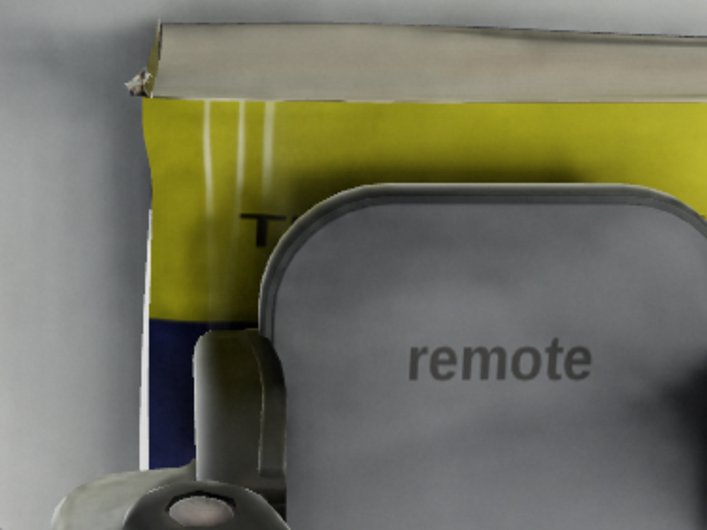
the surface at (645, 344) distance from lens: 16.6 cm.
depth at the surface at (464, 170): 17.2 cm.
the surface at (657, 266) distance from lens: 16.3 cm.
range the surface at (353, 119) to the surface at (645, 344): 3.6 cm.
more distant: the surface at (427, 347) or the surface at (242, 436): The surface at (427, 347).
Distance (the surface at (219, 270), the surface at (657, 266)): 4.4 cm.
depth reading for the surface at (219, 270): 17.3 cm.
